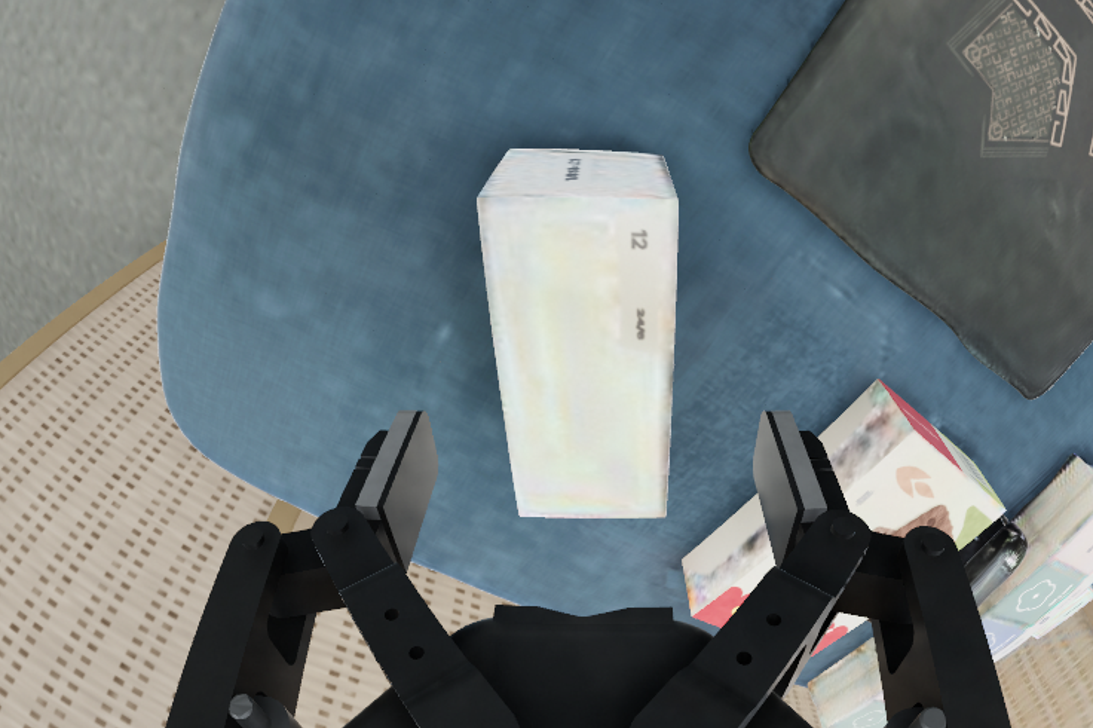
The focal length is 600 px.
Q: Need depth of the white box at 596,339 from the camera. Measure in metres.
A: 0.192m
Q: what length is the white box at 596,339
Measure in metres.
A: 0.137m
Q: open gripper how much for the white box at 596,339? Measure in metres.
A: 0.058m
